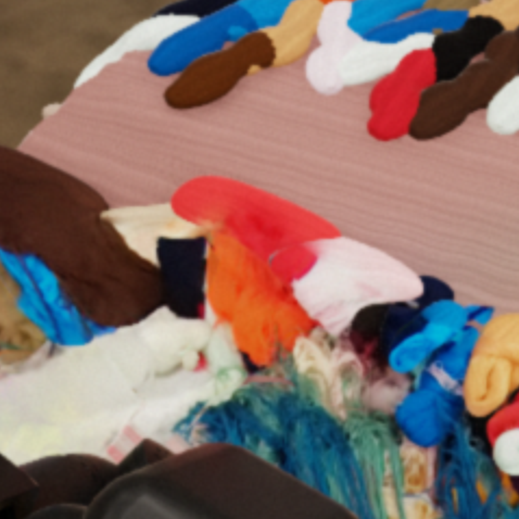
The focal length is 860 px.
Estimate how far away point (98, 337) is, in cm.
135.9
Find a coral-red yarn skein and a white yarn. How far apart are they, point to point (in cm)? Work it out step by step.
Coral-red yarn skein: pixel (259, 233), depth: about 125.4 cm
White yarn: pixel (174, 355), depth: about 134.4 cm
Gap in the image plane: about 23.8 cm
Depth gap = 134.4 - 125.4 = 9.0 cm
Straight-line distance = sqrt(gap in the image plane^2 + depth gap^2) = sqrt(23.8^2 + 9.0^2) = 25.4 cm
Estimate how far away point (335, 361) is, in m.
1.260
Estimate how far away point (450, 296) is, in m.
1.184
